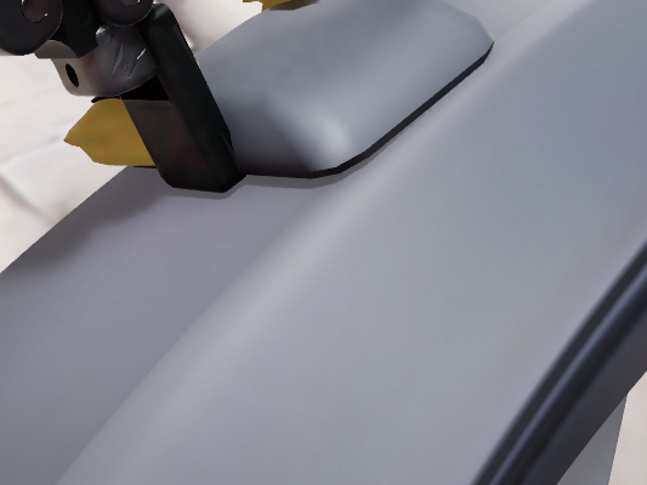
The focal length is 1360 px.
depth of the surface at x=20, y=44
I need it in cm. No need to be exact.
22 cm
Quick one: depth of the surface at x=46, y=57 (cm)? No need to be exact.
25 cm
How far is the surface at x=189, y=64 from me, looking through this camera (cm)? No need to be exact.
25 cm
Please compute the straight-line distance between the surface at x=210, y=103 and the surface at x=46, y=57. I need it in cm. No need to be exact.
3 cm
